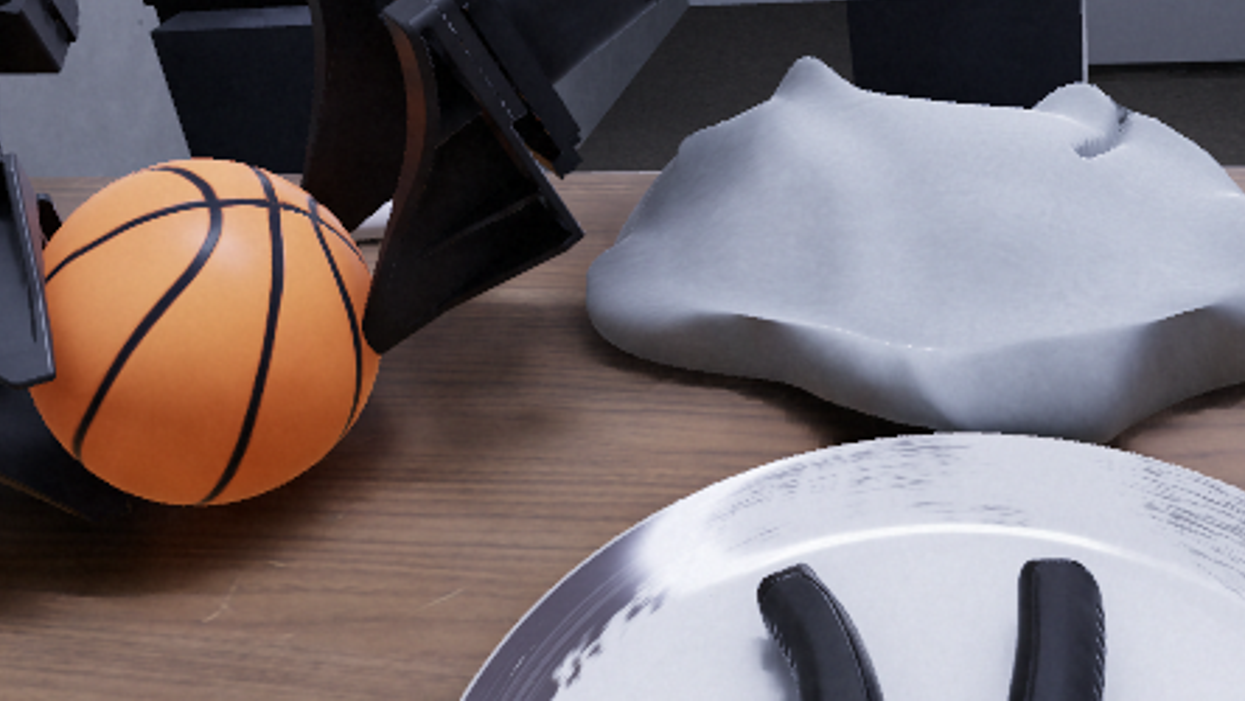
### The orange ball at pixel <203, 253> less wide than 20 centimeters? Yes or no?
yes

